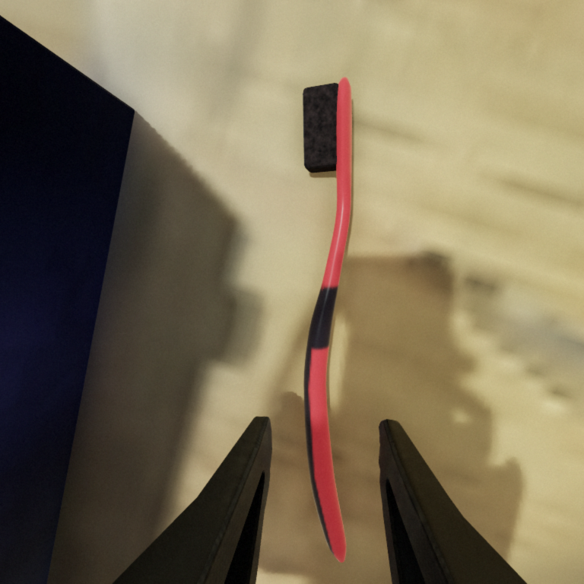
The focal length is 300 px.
(1) closer to camera: the spot at pixel (x=265, y=469) or the spot at pixel (x=46, y=421)?
Solution: the spot at pixel (x=265, y=469)
(2) Depth estimate for the spot at pixel (x=183, y=572), please. Give it in inches. Roughly is fine.
Solution: 2 in
(3) Quick one: depth of the spot at pixel (x=58, y=58), in inches? Roughly is fine.
Solution: 3 in
(4) Am I right that the spot at pixel (x=417, y=504) is closer to the camera than the spot at pixel (x=68, y=354), or not?
Solution: yes
